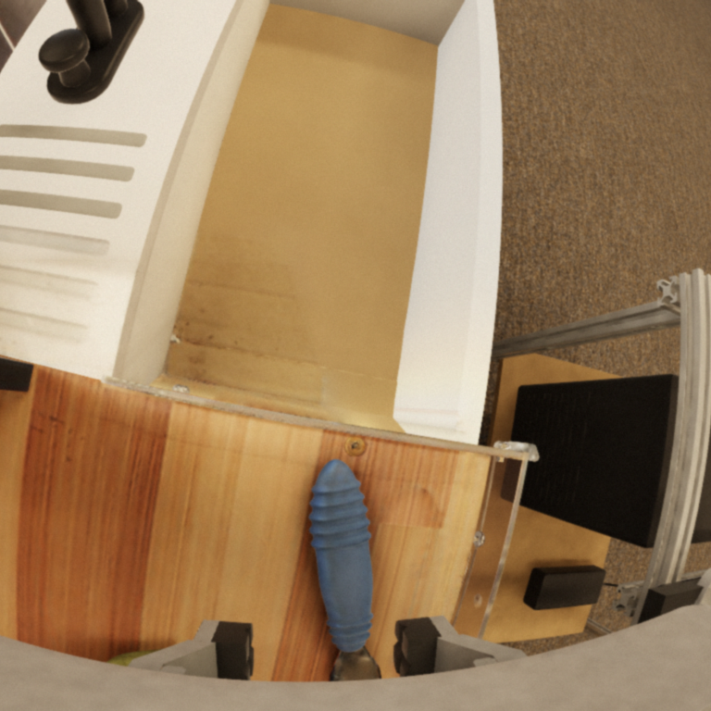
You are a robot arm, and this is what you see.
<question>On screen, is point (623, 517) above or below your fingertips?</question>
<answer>Above.</answer>
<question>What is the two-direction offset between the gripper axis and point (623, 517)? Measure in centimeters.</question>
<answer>29.3 centimeters to the right, 3.3 centimeters down.</answer>
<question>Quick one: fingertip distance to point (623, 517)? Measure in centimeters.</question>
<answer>36.4 centimeters.</answer>
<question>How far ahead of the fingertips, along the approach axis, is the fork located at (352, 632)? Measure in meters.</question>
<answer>0.038 meters.</answer>
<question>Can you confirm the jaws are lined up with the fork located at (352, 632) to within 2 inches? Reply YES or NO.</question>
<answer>YES.</answer>
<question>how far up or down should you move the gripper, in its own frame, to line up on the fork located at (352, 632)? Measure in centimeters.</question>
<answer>1.7 centimeters down.</answer>
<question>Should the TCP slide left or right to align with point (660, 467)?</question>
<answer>Right.</answer>
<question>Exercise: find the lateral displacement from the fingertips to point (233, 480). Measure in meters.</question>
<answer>0.033 meters to the left.</answer>
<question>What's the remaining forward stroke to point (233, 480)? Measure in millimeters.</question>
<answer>44 millimeters.</answer>
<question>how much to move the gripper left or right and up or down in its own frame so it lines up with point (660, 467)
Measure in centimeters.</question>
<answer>30.8 centimeters to the right, 1.5 centimeters up.</answer>
